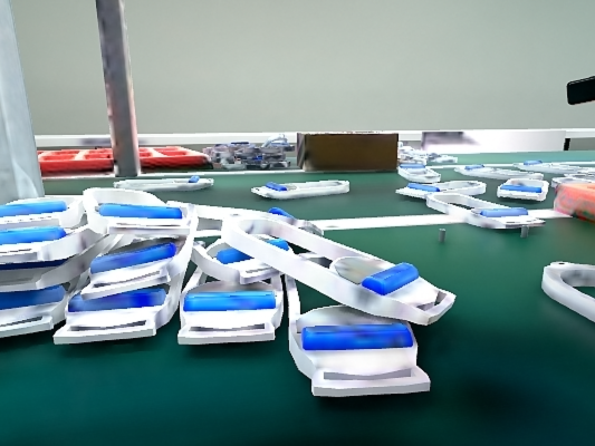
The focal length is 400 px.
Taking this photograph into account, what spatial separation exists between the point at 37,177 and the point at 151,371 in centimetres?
27.1

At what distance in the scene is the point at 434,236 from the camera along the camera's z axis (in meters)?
0.368

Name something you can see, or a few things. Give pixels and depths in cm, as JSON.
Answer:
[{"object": "piled buckle", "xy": [123, 270], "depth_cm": 21.8}]

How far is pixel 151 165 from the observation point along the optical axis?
81.1 cm

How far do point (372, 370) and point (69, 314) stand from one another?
150 mm

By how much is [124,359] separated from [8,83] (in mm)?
270

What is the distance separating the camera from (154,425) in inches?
5.52

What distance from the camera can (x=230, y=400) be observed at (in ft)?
0.502

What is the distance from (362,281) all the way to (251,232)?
0.105 metres

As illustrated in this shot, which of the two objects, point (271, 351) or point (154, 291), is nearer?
point (271, 351)

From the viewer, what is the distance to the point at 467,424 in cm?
14.3

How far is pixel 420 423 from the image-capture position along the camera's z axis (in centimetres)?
14.3

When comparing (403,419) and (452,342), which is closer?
(403,419)

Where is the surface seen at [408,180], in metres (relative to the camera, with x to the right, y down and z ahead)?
(0.196, -0.076, 0.707)

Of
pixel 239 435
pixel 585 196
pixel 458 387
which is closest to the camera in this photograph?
pixel 239 435

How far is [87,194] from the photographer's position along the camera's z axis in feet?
0.971

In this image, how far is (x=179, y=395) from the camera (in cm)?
15.6

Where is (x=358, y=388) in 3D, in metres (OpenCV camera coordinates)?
(0.022, 0.061, 0.146)
